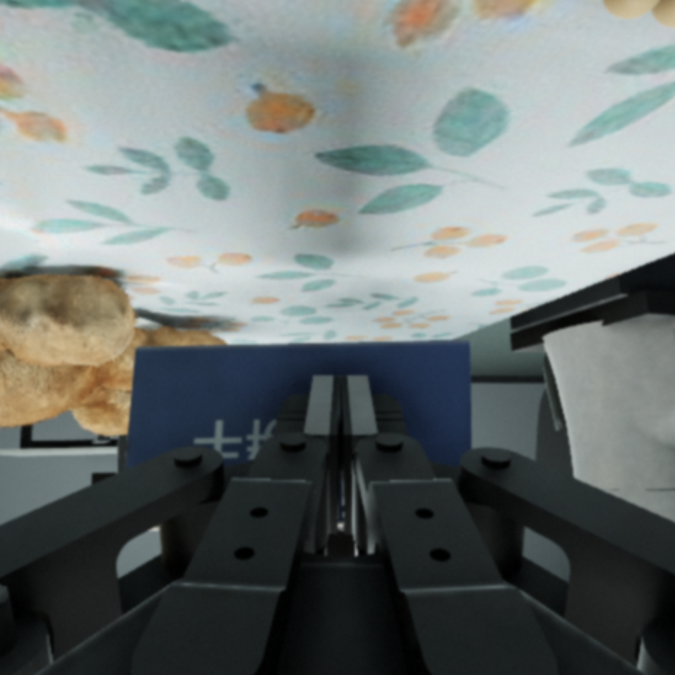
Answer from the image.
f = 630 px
Depth to pixel (x=332, y=138), please. Give it in m. Round it. Reply in plain English. -> It's 0.24m away.
How far does the camera sit from pixel (x=508, y=8) in m? Round it. Reply in plain English. -> Roughly 0.17m from the viewpoint.
farther from camera: pixel (x=408, y=166) or pixel (x=543, y=467)? Reply in plain English. -> I think pixel (x=408, y=166).
Now find how far pixel (x=271, y=184) is from pixel (x=394, y=627). Give it in m. Round it. Reply in plain English. -> Around 0.23m, point to point.
How much distance lies between pixel (x=332, y=138) and pixel (x=672, y=6), point to point in m? Round it. Reply in plain English. -> I get 0.12m.
Roughly how far is pixel (x=543, y=467) from pixel (x=508, y=8) in the actual scene in m? Round it. Reply in plain English. -> Around 0.13m.
